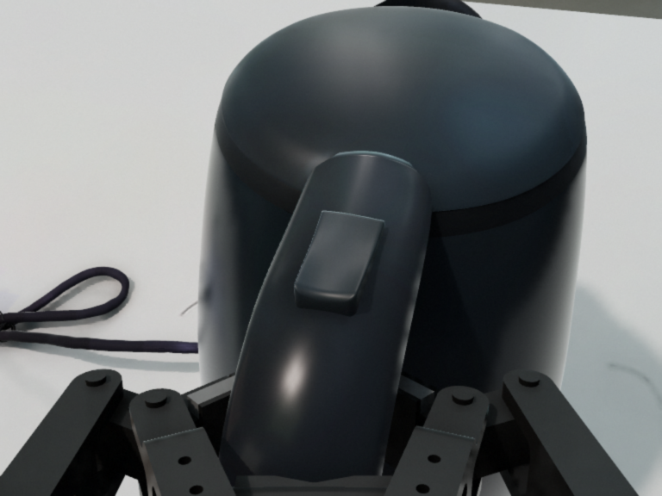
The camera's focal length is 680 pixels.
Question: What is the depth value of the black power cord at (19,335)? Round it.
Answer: 0.46 m

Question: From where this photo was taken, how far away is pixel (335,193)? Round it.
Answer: 0.17 m

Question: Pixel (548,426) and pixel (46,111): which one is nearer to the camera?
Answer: pixel (548,426)

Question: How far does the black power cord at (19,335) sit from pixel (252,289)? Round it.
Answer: 0.32 m

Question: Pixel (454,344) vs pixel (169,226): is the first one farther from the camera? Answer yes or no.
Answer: no

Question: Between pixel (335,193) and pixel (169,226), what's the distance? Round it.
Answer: 0.42 m

